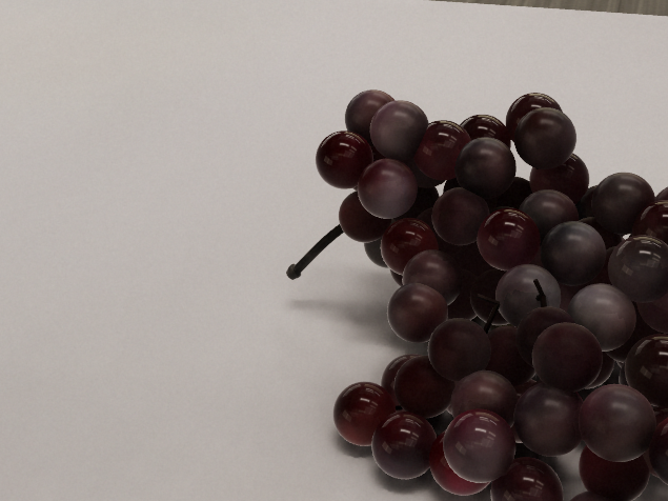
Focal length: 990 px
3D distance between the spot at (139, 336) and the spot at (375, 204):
10.1 cm
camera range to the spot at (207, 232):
39.8 cm
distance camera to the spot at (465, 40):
53.4 cm
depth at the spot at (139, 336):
34.8 cm
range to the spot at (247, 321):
35.0 cm
